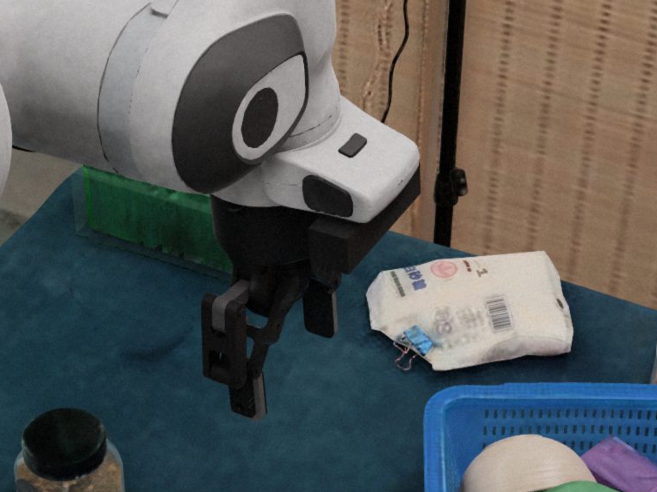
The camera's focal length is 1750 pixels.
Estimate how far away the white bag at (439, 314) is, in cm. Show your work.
Real size ≈ 18.7 cm
Opposite edges: (371, 324), (564, 297)
Apparent size = √((564 − 371)² + (324 − 297)²) = 195 px
Depth = focal length × real size ÷ apparent size = 1750 × 18.7 ÷ 195 = 167.8 cm
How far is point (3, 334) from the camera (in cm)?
163.1
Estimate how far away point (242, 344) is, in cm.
104.9
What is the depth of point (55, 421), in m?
1.41
